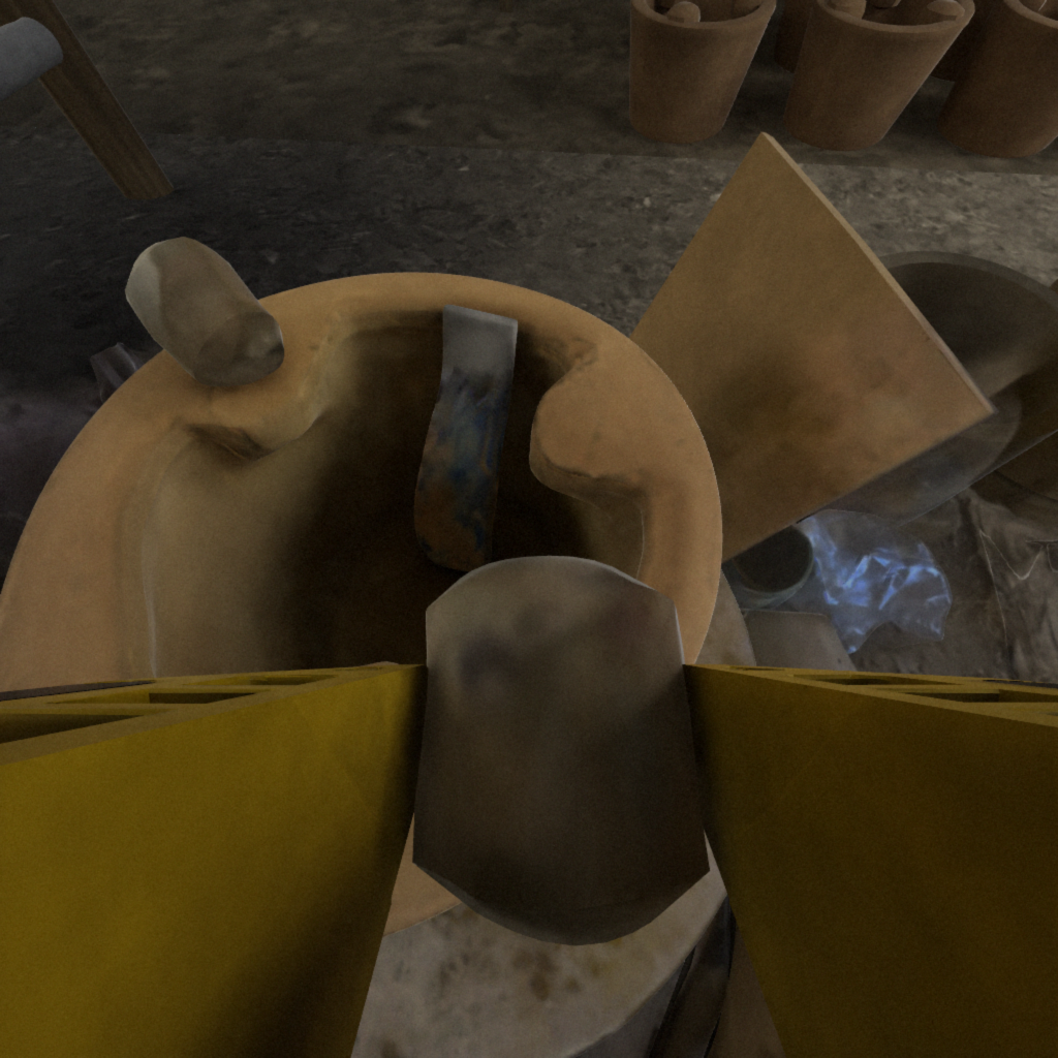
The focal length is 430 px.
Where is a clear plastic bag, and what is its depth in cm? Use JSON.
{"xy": [913, 602], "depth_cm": 45.1}
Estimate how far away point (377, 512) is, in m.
0.35
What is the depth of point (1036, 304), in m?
0.46
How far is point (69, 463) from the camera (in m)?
0.18
